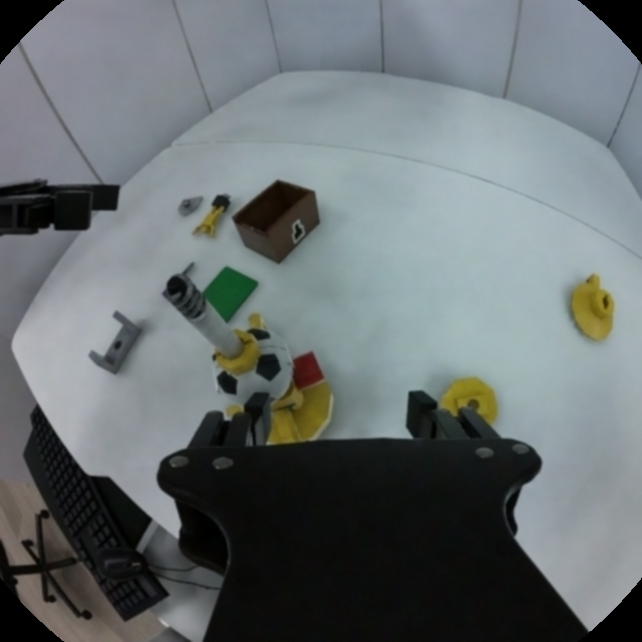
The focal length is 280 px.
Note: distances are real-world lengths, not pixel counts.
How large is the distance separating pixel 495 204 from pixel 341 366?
0.322 meters

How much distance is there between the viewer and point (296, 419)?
191mm

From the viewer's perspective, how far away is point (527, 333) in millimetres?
238

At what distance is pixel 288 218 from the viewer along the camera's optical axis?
0.279 metres

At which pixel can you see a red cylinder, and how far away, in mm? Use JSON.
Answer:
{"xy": [309, 378], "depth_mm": 171}

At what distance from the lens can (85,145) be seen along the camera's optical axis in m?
0.371

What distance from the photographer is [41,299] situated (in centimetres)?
36.0

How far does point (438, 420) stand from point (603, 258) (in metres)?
0.447

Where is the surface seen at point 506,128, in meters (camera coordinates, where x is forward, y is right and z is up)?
(0.450, 0.429, 0.445)

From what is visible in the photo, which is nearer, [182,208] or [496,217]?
[496,217]

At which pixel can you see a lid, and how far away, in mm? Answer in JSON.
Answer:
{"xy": [591, 321], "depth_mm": 215}

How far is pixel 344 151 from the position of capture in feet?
1.368

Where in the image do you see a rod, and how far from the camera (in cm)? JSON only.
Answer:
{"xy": [177, 286], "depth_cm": 7.8}

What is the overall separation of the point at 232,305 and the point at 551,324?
0.348 meters

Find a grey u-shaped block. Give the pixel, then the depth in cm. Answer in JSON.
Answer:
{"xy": [121, 346], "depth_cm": 26.9}

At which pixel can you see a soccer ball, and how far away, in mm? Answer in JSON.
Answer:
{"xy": [257, 338], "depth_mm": 136}

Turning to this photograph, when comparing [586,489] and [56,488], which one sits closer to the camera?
[586,489]

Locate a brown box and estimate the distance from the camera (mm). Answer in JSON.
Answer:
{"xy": [270, 240], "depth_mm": 275}

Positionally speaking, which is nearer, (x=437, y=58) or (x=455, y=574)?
(x=455, y=574)

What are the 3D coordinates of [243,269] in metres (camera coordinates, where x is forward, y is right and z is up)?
(0.314, -0.089, 0.059)

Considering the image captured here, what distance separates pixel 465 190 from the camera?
347mm

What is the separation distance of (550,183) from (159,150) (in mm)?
880

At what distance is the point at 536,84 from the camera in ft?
1.499
